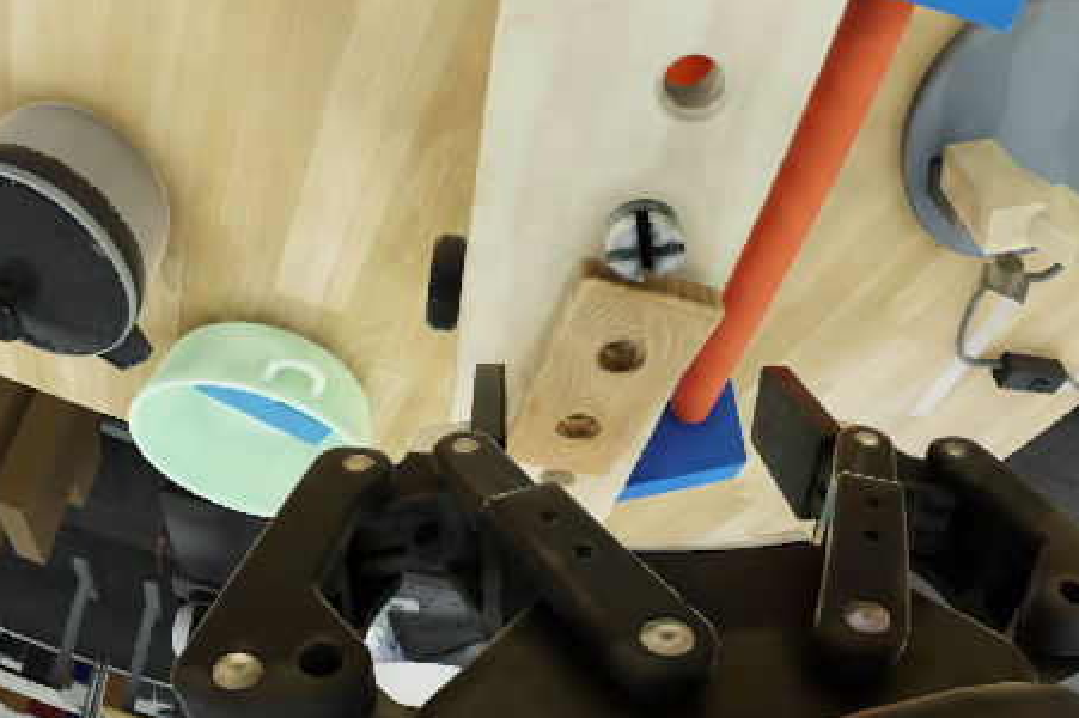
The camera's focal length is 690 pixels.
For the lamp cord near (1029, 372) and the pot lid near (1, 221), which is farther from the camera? lamp cord
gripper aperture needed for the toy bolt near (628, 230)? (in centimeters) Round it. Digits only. 2
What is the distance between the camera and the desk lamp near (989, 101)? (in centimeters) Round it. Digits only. 24
